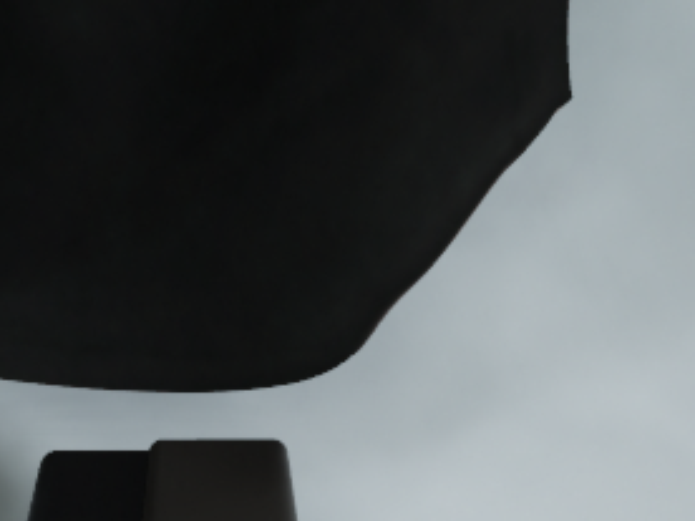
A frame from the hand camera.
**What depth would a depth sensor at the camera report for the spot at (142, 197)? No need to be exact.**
Close to 13 centimeters.

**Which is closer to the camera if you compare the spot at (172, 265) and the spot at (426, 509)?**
The spot at (172, 265) is the nearer one.

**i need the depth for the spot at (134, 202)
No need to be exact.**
The depth is 13 centimeters.

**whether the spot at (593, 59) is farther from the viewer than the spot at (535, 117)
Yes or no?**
yes

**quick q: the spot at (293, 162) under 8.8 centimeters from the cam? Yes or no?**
no

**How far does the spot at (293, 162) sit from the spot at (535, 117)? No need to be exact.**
About 2 centimeters apart.

